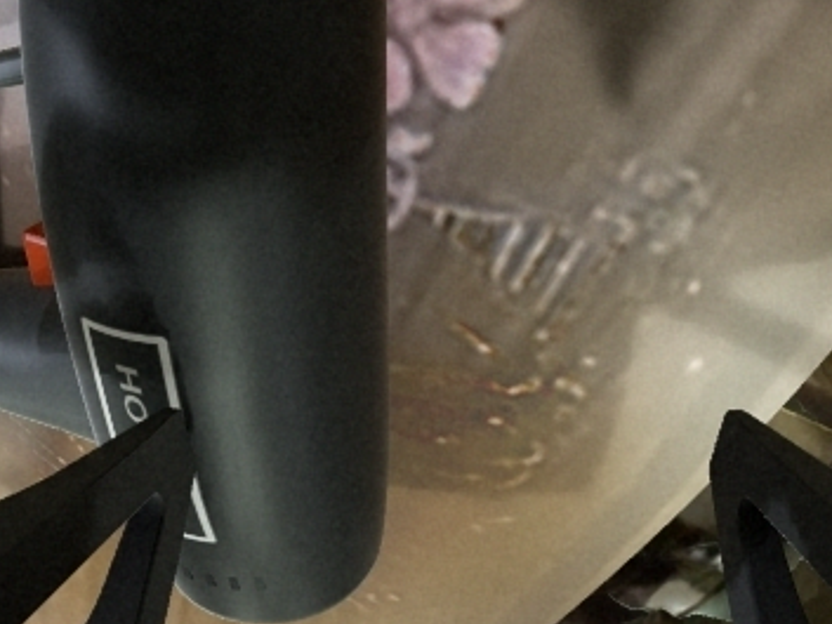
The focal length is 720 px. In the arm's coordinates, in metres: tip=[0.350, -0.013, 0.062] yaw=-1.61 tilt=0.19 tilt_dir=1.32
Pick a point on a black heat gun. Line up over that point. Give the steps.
Black heat gun: at (215, 69)
Spot straight below the gripper: (509, 261)
Error right in the picture ~ -0.035 m
Error up in the picture ~ 0.059 m
Picture right, in the arm's axes = (cos(yaw), sin(yaw)) = (cos(-1.61), sin(-1.61)) = (-0.039, -0.999)
Picture up, in the arm's axes = (-sin(yaw), cos(yaw)) = (0.999, -0.039)
Move = error right * picture right + error up * picture up = -0.035 * (-0.039, -0.999) + 0.059 * (0.999, -0.039) = (0.060, 0.033) m
Goal = tip + move = (0.350, -0.013) + (0.060, 0.033) = (0.410, 0.020) m
Length of the move = sqrt(0.060**2 + 0.033**2) = 0.068 m
Lined up before the move (within 0.02 m)? 0.068 >= 0.02, so no
